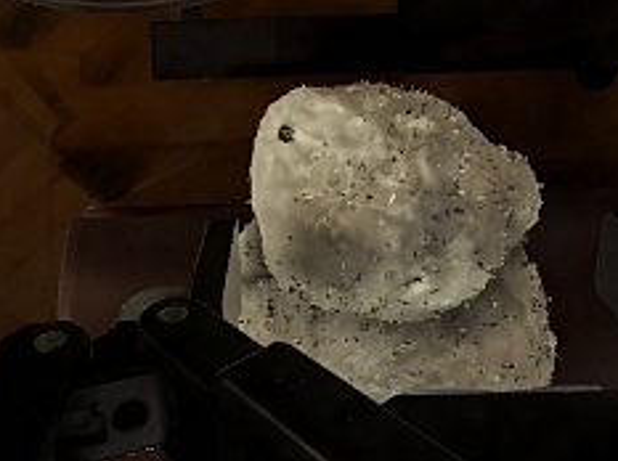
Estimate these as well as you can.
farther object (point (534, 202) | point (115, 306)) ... Point (115, 306).
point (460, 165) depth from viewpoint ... 142 mm.
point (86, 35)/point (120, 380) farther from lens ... Point (86, 35).
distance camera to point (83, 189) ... 849 mm.
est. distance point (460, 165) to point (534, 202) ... 44 mm.
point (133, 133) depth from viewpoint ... 844 mm.
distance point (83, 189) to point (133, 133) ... 94 mm.
